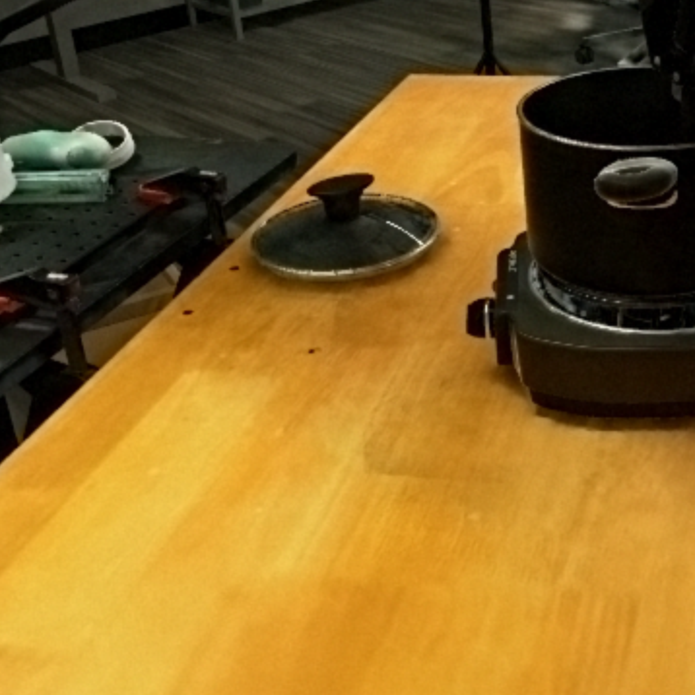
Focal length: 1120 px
Tell me the distance between the camera and the hand controller near (80, 152). Use a full sentence.
=> From where the picture was taken, the hand controller near (80, 152) is about 1184 mm away.
Give me the range from the camera to the spot at (136, 614). Use a full sentence.
=> The estimated depth of the spot at (136, 614) from the camera is 624 mm.
camera to the spot at (406, 418) distance pls
Use a full sentence.
=> The distance from the camera to the spot at (406, 418) is 749 mm.
